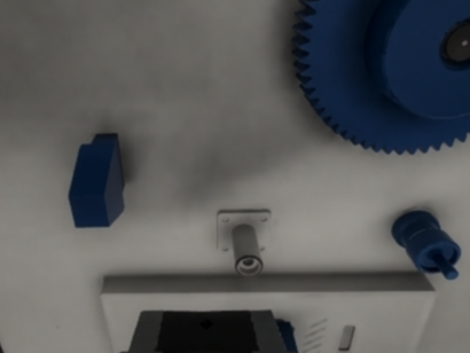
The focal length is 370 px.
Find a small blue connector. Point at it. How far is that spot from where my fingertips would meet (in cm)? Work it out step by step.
Where the fingertips would meet: at (206, 336), depth ≈ 8.7 cm
Small blue connector: at (406, 229), depth ≈ 11.9 cm
Forward = object depth − fingertip depth = 11.9 − 8.7 = 3.2 cm
Right of the fingertips ≈ 6.6 cm
Down from the fingertips ≈ -1.9 cm
Straight-line distance = √(forward² + right² + down²) = √(3.2² + 6.6² + (-1.9)²) = 7.6 cm
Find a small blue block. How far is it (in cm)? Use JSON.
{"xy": [98, 162], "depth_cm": 9.6}
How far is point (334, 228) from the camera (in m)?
0.126
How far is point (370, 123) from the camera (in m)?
0.097
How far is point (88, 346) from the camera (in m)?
0.158
